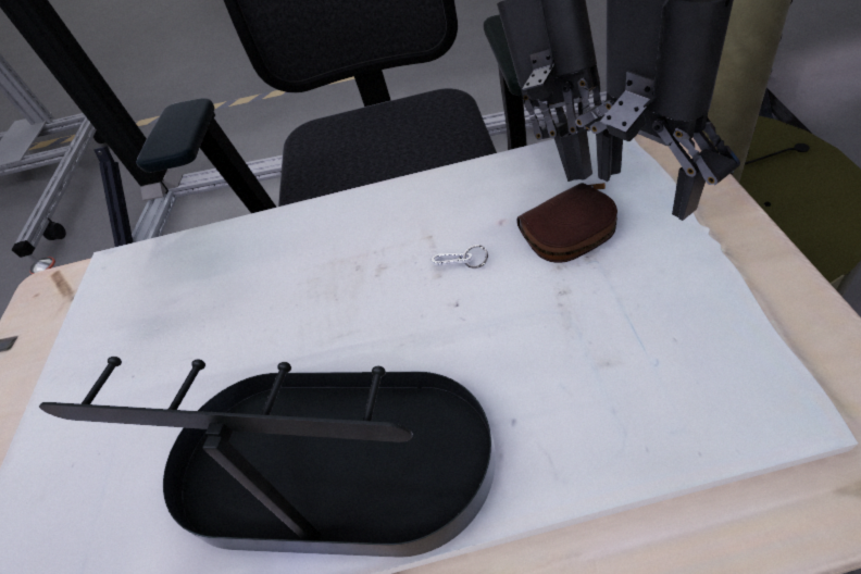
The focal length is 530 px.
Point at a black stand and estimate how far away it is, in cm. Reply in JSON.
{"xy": [274, 474], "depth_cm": 48.7}
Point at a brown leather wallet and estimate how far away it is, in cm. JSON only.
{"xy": [553, 222], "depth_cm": 62.1}
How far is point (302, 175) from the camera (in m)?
1.15
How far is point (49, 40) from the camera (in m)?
1.50
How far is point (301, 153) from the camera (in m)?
1.20
